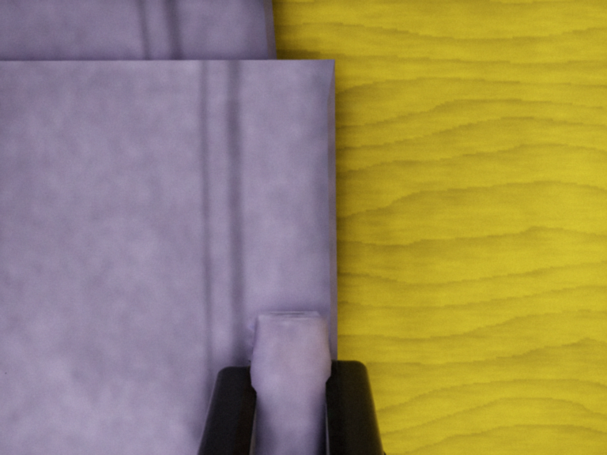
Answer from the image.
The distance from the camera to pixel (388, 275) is 11.7 cm.
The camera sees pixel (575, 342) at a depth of 11.9 cm.
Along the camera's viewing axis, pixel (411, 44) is 11.0 cm out.
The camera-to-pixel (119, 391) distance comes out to 10.6 cm.
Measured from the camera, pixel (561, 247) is 11.6 cm away.
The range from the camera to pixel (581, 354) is 12.0 cm.
